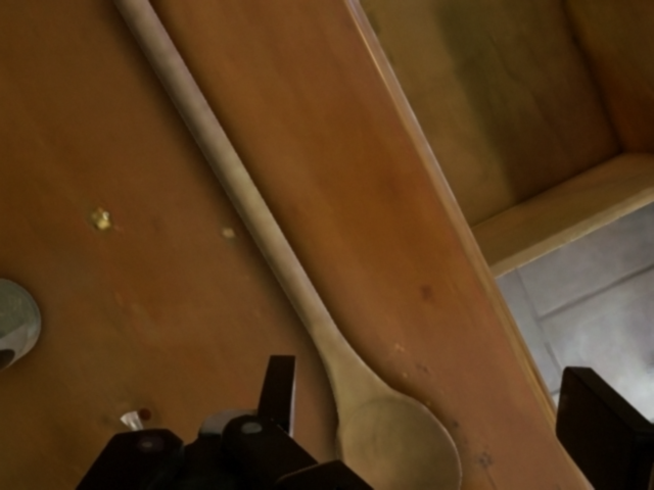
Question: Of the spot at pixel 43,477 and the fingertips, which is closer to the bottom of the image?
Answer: The spot at pixel 43,477 is closer to the bottom edge than the fingertips.

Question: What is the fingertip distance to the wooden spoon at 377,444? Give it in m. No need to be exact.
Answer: Distance from the claw tips to the wooden spoon at 377,444 is estimated at 0.14 metres.

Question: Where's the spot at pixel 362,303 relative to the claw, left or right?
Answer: To center on the spot at pixel 362,303, the arm must translate left.

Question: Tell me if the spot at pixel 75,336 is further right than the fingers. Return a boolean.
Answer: false

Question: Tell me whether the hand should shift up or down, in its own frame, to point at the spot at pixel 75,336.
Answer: In the gripper frame, pointing straight at the spot at pixel 75,336 requires the gripper to move down.

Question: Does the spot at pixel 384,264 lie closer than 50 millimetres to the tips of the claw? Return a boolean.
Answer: false

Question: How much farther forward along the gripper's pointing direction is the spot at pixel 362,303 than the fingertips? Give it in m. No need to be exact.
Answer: Along the tool axis, the spot at pixel 362,303 sits beyond the tool tip by 0.12 metres.

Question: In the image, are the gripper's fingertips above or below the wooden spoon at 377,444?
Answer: The gripper's fingertips appear above the wooden spoon at 377,444 in the image.

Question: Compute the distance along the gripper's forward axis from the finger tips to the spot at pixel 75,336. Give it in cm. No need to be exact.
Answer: Only counting the approach direction, the spot at pixel 75,336 is forward of the fingertip plane by 12 centimetres.

